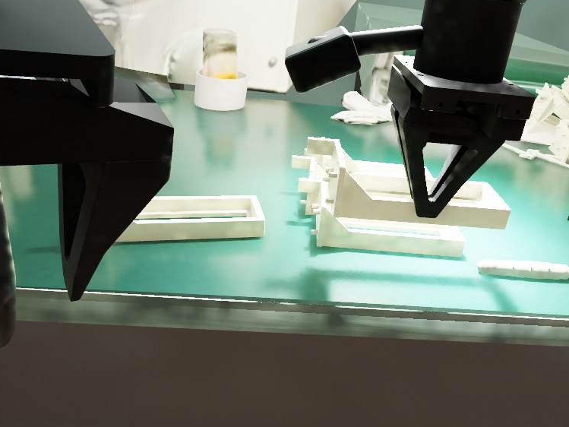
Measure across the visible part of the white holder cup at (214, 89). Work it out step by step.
Real span ≈ 8.1 cm
Opposite edges: (195, 89), (246, 91)
Apparent span = √((246 − 195)² + (91 − 89)²) = 51 px
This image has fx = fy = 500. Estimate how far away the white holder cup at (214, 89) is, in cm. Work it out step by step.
Distance = focal length × real span / apparent span = 500 × 8.1 / 51 = 79.4 cm
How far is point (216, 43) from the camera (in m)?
0.755
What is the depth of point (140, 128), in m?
0.134
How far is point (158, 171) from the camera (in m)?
0.142
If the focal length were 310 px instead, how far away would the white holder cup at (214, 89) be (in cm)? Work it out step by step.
Distance = focal length × real span / apparent span = 310 × 8.1 / 51 = 49.2 cm
